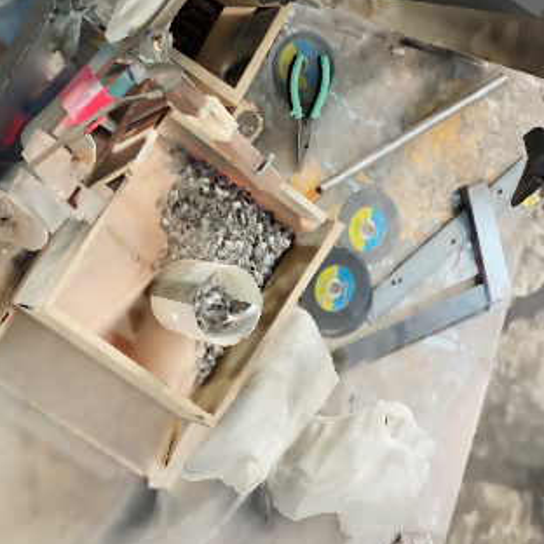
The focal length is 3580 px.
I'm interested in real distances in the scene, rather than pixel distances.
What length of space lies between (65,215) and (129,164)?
0.940 ft

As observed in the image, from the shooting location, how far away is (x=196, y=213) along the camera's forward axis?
4424 millimetres

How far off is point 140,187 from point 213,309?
0.174 m

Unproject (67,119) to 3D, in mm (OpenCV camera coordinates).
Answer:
(-228, -170, 3995)

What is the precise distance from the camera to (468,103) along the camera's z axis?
4616 millimetres

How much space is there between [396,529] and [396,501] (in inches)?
2.08

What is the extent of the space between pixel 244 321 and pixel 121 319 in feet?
0.498

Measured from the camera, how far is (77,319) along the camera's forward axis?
435.5 cm

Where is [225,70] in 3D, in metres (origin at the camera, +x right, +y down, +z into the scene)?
(-0.056, -0.243, 4.326)

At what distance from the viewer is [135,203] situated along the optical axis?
437.5 cm

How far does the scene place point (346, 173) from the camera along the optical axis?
178.38 inches

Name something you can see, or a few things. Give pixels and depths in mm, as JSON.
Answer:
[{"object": "grey steel flat bar", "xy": [384, 297], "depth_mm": 4602}, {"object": "cutting disc", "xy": [384, 210], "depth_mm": 4585}, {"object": "off-white plastic bag", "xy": [312, 471], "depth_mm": 4490}]

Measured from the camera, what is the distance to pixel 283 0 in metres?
4.127

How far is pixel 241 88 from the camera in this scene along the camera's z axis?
4294mm

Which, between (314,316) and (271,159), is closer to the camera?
(271,159)

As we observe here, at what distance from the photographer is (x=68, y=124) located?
399.7cm
